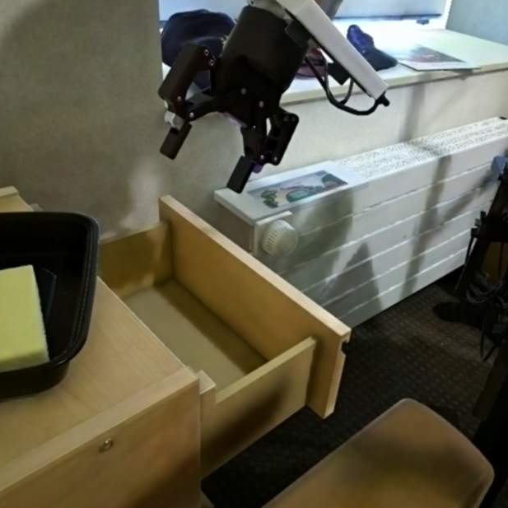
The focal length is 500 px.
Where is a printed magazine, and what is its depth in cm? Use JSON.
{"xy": [428, 60], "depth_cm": 130.6}
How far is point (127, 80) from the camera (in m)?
0.738
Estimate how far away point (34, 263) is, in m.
0.507
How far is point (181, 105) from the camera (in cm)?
46.0
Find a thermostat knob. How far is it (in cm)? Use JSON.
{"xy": [278, 237], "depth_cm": 87.7}
